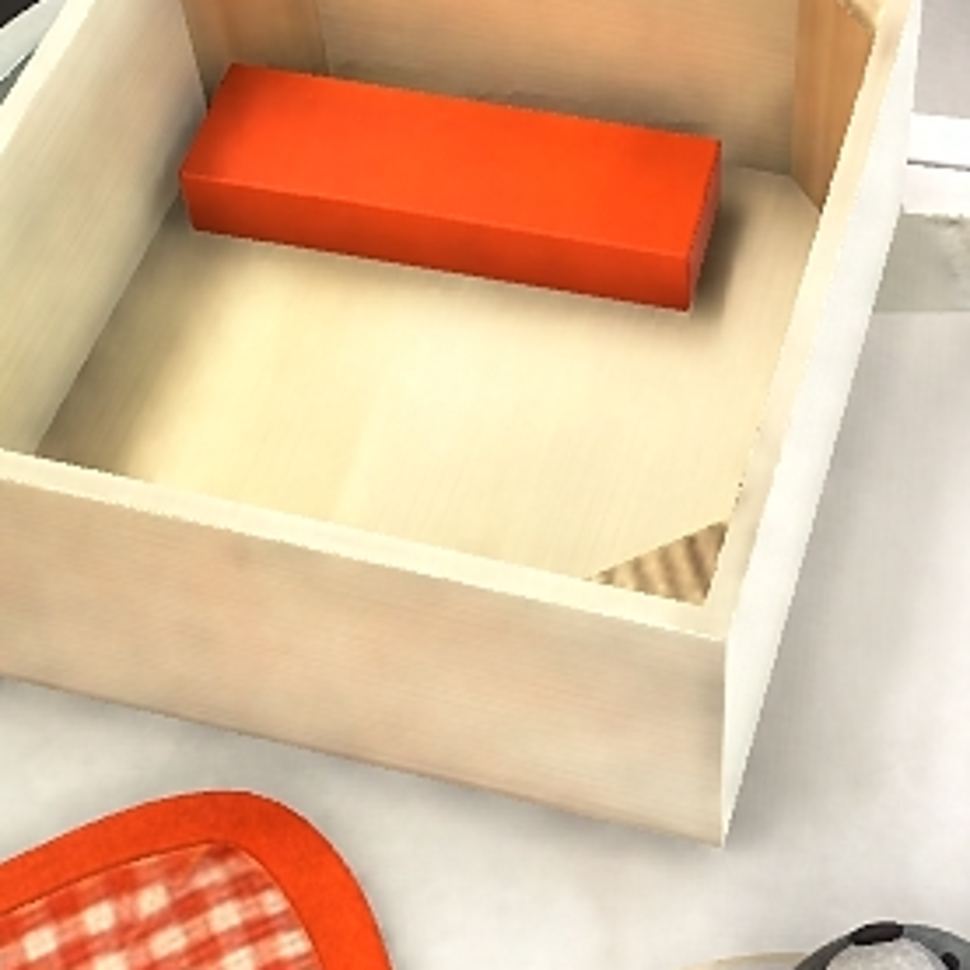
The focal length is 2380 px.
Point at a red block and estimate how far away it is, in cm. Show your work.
Position in the image: (639, 180)
Edge pixels: (192, 142), (710, 227)
Size in the image = √((710 - 192)² + (227 - 142)²) = 525 px
Real size ≈ 9.2 cm
Depth = focal length × real size / size in the image = 2380 × 9.2 / 525 = 41.7 cm
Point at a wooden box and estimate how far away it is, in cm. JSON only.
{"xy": [534, 618], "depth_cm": 31.6}
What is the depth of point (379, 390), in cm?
40.3
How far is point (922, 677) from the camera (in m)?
0.375
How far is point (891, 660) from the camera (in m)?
0.377
